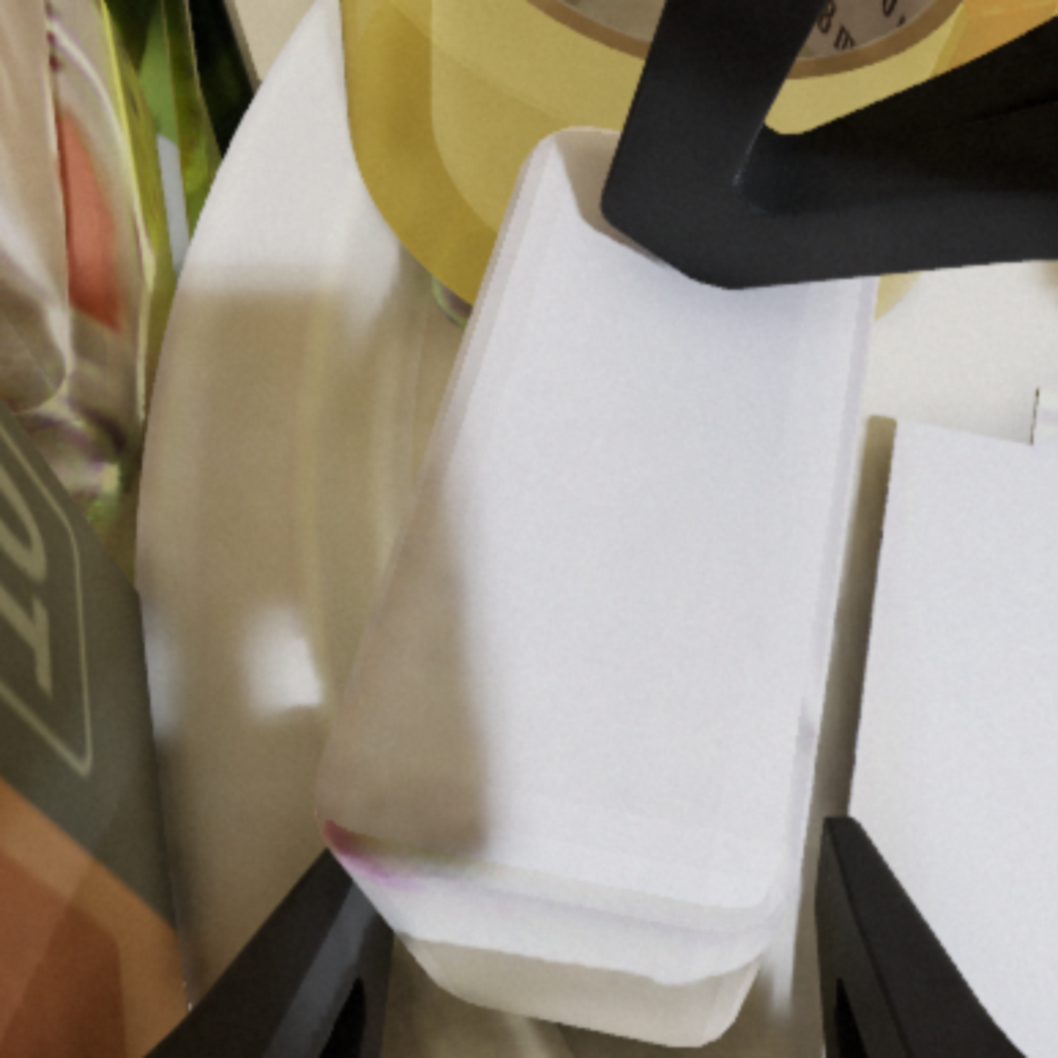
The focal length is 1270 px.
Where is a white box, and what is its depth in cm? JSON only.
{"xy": [526, 859], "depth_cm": 9.3}
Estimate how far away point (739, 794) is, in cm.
9.5
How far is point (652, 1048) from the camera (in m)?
0.154
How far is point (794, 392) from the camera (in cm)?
11.3
